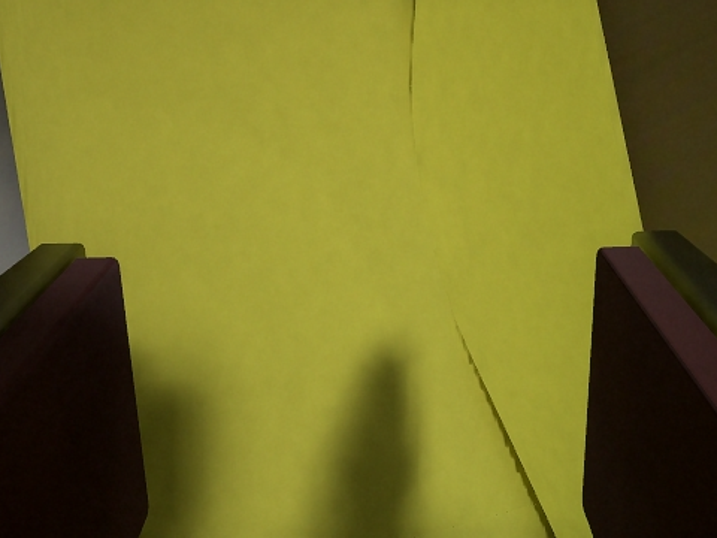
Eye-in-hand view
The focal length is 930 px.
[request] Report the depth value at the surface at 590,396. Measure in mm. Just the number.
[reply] 74
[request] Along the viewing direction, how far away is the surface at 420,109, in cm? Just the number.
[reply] 16.3
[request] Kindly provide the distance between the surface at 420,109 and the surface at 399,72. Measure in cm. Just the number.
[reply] 0.8
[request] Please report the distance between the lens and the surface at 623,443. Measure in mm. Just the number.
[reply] 63
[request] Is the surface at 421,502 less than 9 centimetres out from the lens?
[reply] no
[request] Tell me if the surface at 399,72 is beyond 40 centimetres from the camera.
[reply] no
